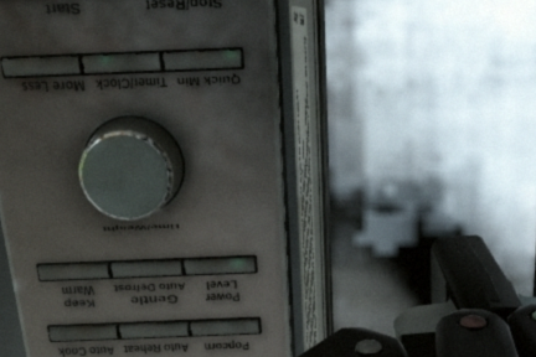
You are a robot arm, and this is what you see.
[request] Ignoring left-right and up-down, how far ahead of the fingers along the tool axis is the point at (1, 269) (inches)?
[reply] 6.3 in
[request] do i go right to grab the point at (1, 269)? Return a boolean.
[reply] False
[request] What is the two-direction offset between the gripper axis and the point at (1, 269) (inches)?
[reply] 6.5 in to the left, 2.7 in down
